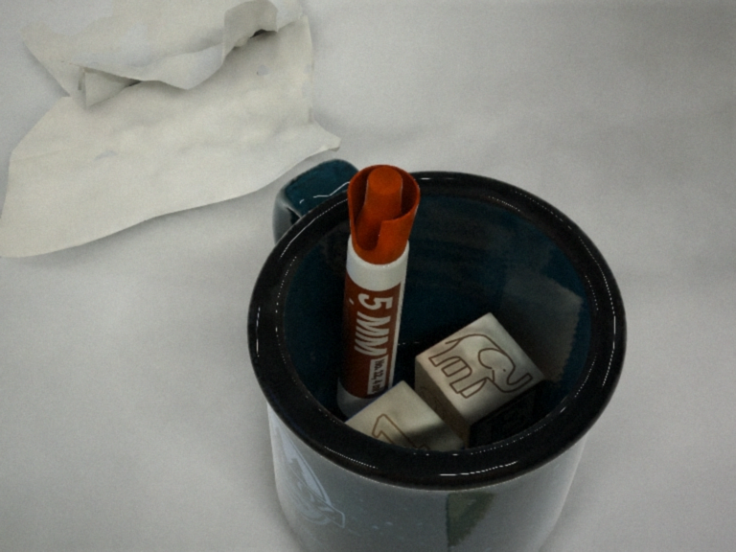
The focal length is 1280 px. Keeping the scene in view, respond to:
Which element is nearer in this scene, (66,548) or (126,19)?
(66,548)

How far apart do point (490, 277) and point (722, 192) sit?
5.45 inches

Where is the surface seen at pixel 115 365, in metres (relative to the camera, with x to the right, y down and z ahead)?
(-0.089, 0.032, 0.452)

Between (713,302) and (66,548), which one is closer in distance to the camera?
(66,548)

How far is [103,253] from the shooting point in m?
0.479

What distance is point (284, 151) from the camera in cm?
47.9

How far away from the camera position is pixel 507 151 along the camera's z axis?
507mm

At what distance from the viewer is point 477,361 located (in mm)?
400

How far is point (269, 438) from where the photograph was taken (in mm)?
436

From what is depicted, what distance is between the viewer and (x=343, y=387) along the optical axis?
40.8cm

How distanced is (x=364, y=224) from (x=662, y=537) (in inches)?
6.25

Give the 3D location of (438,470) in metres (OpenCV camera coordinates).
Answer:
(0.018, 0.049, 0.325)

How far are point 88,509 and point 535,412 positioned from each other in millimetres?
149

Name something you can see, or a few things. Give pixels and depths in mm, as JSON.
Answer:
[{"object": "marker", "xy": [373, 365], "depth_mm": 389}, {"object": "crumpled white tissue", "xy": [179, 29], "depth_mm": 541}]

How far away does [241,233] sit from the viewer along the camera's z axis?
1.590ft

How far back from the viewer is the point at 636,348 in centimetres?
45.6

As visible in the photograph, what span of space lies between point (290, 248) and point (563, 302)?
8.2 cm

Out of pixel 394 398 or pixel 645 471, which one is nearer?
pixel 394 398
